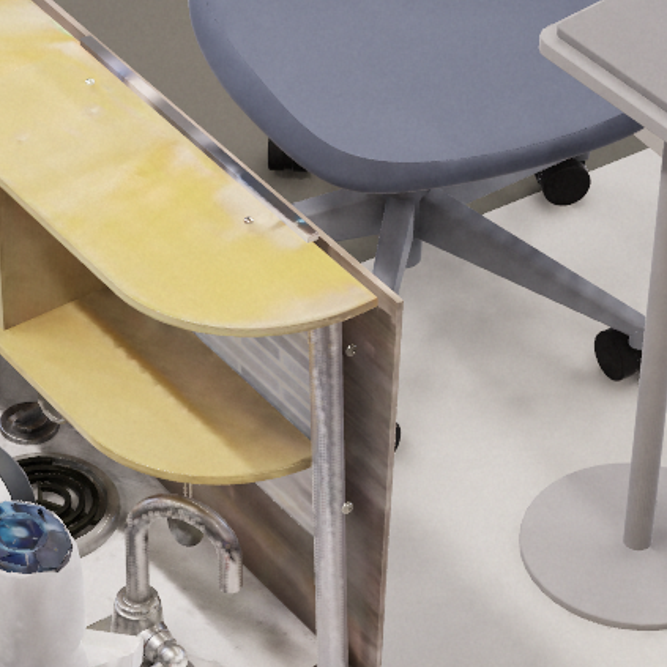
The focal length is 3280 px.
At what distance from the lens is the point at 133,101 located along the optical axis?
8.432 feet

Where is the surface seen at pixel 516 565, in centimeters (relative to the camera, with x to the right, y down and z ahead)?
(20.0, 25.4, 359.2)

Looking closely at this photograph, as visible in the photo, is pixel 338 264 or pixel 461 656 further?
pixel 461 656

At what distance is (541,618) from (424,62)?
61.2 cm

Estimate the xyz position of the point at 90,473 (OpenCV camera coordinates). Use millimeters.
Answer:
(-210, 122, 2848)

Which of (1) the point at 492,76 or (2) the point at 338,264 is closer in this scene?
(2) the point at 338,264

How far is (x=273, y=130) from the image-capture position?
3.491 meters

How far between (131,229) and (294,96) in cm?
105.7

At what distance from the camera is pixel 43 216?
2454 millimetres

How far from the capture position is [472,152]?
3.446 meters

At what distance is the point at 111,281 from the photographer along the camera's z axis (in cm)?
239.7

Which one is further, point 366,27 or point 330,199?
point 330,199

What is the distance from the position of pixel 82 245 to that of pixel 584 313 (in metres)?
1.448

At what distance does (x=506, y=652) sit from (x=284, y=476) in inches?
37.39

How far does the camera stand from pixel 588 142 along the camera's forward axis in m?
3.494

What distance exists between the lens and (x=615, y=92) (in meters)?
3.118

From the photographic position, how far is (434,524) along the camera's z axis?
11.943ft
